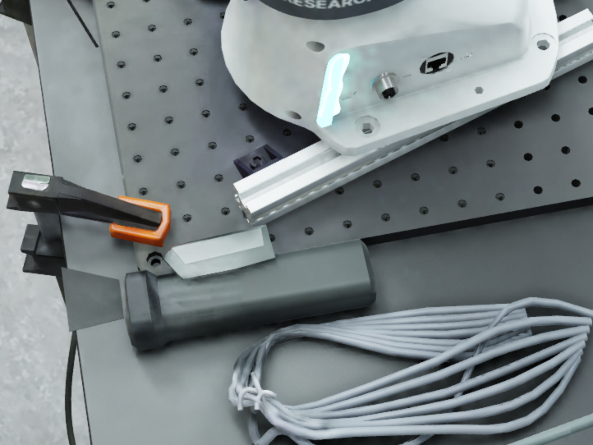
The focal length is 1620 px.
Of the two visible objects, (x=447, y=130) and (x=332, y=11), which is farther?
(x=447, y=130)

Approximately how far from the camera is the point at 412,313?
3.390ft

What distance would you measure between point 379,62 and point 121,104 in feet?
0.64

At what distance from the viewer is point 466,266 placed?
1058 millimetres

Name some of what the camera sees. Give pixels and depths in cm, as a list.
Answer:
- dark grey cylinder [222, 280]: 101.9 cm
- tied grey cable [485, 323]: 102.9 cm

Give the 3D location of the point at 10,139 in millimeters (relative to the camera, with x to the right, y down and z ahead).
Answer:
(-349, -101, 1963)

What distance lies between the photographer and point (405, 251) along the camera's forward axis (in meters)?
1.06

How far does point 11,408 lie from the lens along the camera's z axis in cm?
180.7

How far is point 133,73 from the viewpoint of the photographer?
1.11 metres

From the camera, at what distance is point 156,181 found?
1.08 meters

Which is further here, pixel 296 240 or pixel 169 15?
pixel 169 15

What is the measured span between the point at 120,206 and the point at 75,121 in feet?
0.33

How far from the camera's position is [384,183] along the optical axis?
107.2 cm

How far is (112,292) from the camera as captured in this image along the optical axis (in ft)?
3.46

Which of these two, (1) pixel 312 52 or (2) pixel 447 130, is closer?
(1) pixel 312 52

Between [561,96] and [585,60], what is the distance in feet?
0.10

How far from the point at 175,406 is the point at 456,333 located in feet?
0.60

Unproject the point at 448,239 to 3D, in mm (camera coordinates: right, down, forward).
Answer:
(100, 11, 1068)
